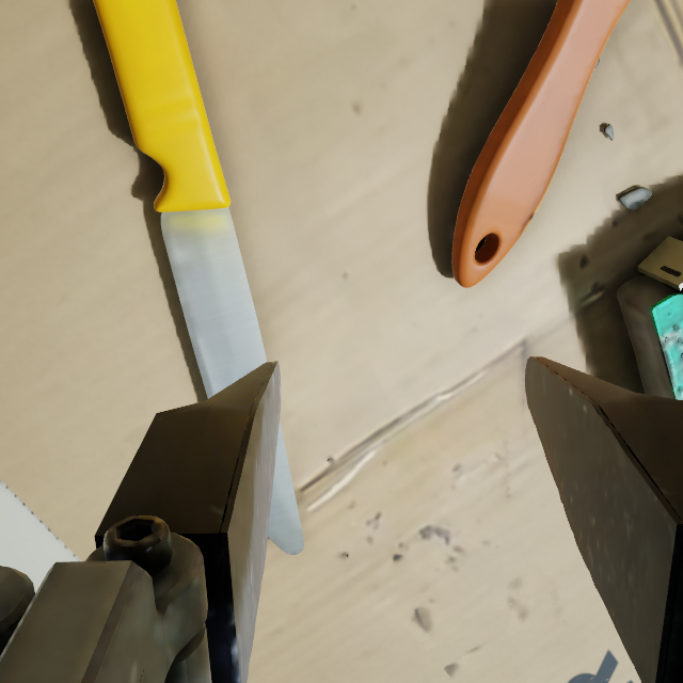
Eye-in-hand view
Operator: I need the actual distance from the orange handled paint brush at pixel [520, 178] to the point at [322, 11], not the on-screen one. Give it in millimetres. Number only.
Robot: 75
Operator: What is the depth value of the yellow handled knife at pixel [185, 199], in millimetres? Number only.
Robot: 229
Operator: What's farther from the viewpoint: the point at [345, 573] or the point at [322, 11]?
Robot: point at [345, 573]
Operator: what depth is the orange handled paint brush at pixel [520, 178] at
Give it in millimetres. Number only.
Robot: 243
